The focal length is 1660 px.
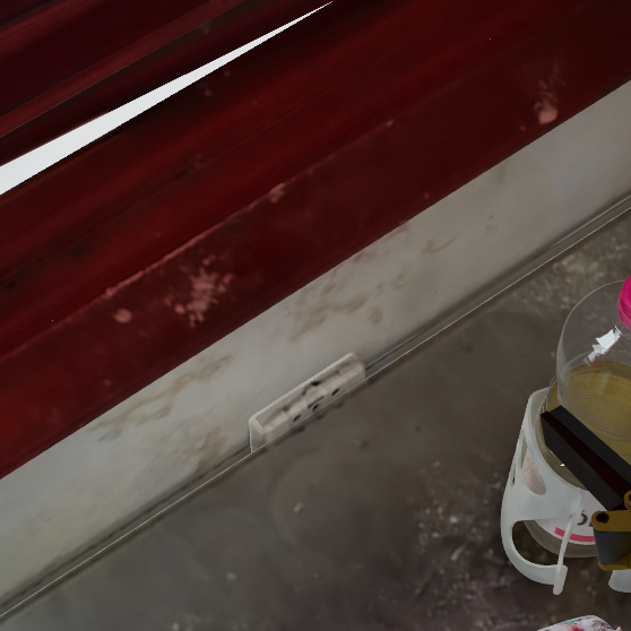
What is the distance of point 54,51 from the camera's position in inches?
34.09

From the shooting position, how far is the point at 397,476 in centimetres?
101.2

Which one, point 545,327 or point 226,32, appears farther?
point 545,327

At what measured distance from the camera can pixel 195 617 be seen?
0.967m

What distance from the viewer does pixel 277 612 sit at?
969mm

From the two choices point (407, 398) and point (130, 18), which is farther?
point (407, 398)

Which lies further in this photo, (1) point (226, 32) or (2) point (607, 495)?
(1) point (226, 32)

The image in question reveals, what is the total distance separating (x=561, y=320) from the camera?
41.96 inches

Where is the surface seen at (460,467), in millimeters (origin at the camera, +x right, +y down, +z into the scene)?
(89, 93, 1015)

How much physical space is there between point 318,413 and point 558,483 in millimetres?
217

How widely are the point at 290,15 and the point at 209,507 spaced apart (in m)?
0.297

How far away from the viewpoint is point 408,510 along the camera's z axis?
1.001 m

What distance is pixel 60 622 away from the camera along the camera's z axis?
96.5 centimetres

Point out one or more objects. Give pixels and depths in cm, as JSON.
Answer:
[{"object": "white wall socket", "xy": [337, 382], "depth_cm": 102.8}]

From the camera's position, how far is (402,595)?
0.974 metres

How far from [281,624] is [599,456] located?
0.267 metres

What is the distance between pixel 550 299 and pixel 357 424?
15.5 cm

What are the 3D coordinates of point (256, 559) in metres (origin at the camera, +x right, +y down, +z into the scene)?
(-0.035, 0.145, 0.985)
